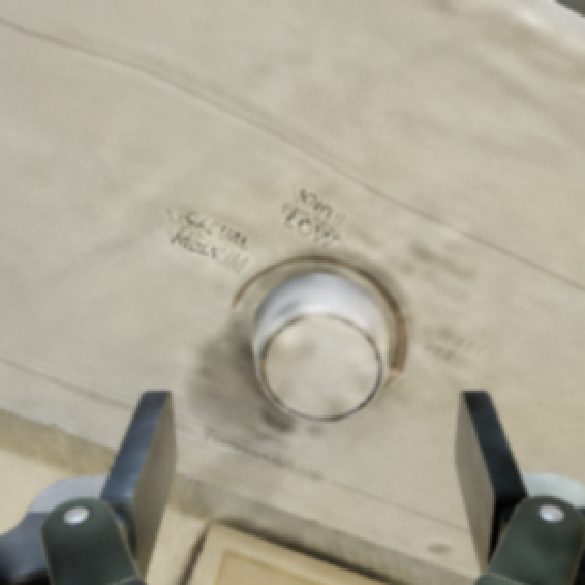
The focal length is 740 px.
Give me the depth of the dryer control knob near column 315, row 373. Reply in plain English.

From where the picture was taken, the dryer control knob near column 315, row 373 is about 19.0 cm away.

Edge to edge, how wide is the dryer control knob near column 315, row 373? Reply in plain English.

The true width of the dryer control knob near column 315, row 373 is 3.5 cm.

